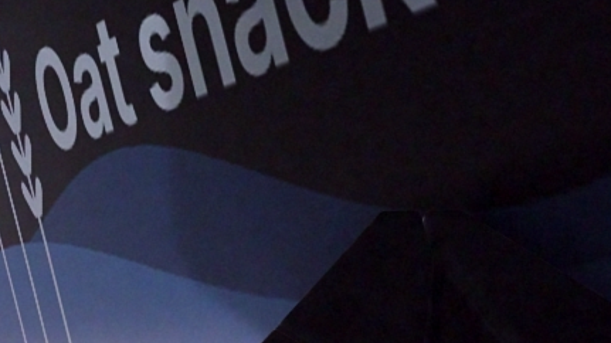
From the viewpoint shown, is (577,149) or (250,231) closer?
(577,149)

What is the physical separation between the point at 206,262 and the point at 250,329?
13 millimetres

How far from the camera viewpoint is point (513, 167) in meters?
0.100

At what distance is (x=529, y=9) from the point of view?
94mm

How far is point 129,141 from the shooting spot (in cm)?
16.5

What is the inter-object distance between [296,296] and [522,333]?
65mm

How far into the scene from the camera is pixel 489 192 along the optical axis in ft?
0.339

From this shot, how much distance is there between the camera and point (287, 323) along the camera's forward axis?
0.075 m

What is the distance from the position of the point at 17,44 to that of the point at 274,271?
84mm

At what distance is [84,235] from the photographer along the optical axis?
18.8 cm

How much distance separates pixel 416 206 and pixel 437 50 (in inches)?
0.70

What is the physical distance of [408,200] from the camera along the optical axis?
11.3cm

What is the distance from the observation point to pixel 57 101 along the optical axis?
0.185 metres

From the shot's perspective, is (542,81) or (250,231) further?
(250,231)

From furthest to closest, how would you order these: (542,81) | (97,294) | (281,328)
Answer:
(97,294) → (542,81) → (281,328)

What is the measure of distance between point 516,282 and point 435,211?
2.2cm

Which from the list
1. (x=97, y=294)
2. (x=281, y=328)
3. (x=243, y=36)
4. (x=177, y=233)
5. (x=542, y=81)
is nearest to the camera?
(x=281, y=328)

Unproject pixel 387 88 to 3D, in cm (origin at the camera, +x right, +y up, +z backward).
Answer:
(0.9, 0.9, -11.2)

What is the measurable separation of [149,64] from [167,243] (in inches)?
1.11

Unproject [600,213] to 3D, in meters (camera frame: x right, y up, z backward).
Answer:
(0.026, -0.004, -0.093)

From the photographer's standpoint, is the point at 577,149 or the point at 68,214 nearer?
the point at 577,149

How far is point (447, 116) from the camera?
106 millimetres

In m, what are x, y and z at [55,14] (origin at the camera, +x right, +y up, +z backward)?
(-0.043, 0.027, -0.178)
